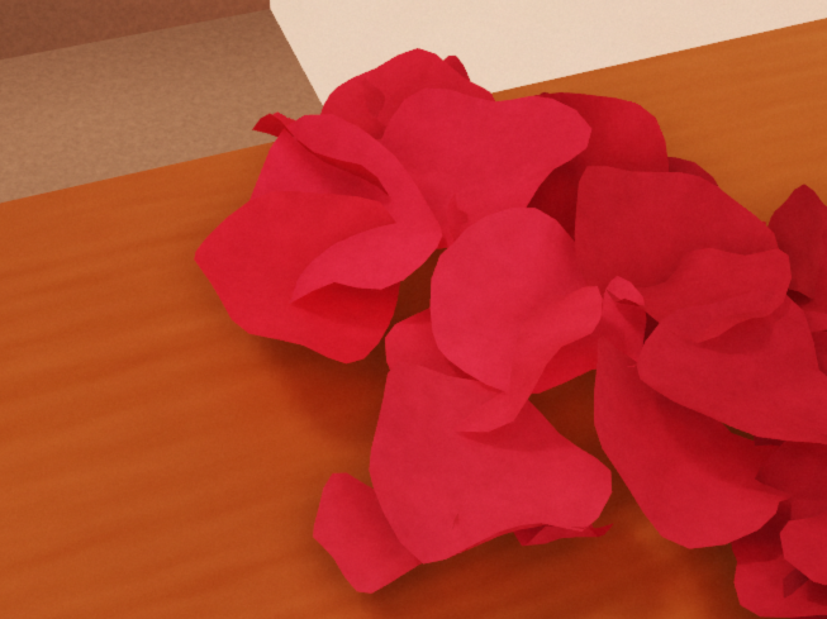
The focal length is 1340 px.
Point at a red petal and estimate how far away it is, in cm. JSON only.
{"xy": [429, 403], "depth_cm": 22.9}
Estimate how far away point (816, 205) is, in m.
0.27
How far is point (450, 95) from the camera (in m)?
0.27
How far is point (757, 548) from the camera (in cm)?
22.1
